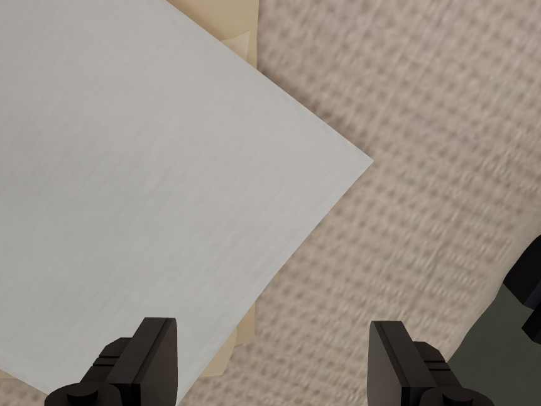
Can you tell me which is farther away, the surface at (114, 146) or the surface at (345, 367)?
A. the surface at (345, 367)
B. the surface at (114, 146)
A
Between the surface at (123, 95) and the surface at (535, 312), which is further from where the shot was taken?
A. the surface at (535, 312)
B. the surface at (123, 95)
A
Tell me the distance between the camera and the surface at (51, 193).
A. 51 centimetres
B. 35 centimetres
B
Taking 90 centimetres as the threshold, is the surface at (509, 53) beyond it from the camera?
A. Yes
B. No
B
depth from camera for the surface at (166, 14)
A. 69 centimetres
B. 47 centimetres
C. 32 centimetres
C
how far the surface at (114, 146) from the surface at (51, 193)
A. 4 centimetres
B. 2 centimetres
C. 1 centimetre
A
